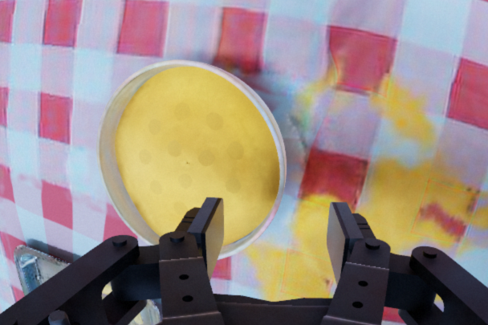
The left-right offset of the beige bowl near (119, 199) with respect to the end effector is 0.10 meters to the left.
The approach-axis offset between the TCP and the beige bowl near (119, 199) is 0.06 meters.
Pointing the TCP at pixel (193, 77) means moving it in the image up.
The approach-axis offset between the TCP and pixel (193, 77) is 0.05 meters.
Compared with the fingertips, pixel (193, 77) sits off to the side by 0.05 meters to the left.
